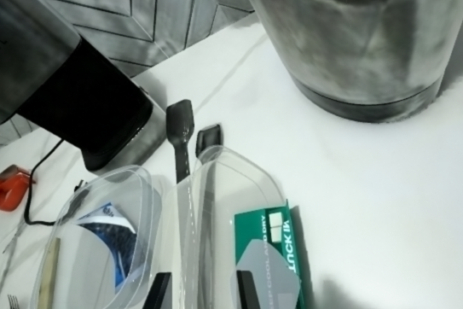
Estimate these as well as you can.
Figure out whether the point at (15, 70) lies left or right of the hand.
Left

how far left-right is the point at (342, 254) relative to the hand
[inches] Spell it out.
Right: four inches

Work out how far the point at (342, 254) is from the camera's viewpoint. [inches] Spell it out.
Eight inches

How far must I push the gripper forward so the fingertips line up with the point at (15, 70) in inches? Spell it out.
Six inches

